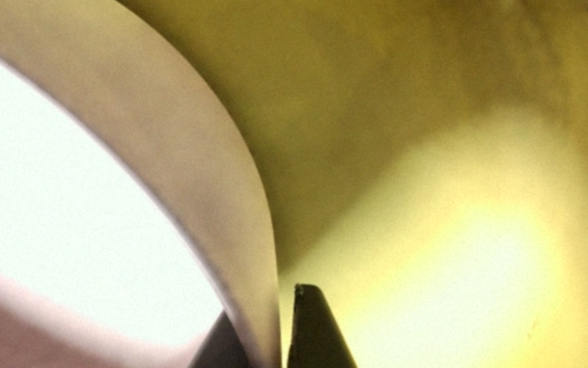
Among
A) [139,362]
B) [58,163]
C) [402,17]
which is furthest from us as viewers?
[139,362]

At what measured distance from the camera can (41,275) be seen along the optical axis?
0.436 feet

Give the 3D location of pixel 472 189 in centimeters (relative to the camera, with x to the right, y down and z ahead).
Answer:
(3.0, 0.1, 10.9)

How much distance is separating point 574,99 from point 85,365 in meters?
0.114

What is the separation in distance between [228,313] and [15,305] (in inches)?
3.59

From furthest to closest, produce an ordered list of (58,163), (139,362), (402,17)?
(139,362) → (58,163) → (402,17)

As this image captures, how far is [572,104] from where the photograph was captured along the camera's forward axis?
0.089 m

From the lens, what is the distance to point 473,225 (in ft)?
0.368

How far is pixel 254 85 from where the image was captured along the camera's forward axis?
108 mm

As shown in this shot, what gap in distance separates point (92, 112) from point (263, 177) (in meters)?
0.060

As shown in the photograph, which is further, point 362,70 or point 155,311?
point 155,311

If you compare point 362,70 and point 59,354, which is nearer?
point 362,70

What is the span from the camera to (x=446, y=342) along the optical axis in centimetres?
12.7

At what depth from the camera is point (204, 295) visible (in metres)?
0.127

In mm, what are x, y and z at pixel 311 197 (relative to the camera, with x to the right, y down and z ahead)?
(3, 2, 117)

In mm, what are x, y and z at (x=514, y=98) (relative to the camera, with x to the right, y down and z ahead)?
(33, -13, 98)

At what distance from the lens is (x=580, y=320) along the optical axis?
102 millimetres

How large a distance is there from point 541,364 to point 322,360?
59 millimetres

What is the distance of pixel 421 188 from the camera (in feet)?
0.364

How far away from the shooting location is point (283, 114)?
0.110 m

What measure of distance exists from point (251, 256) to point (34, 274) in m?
0.075
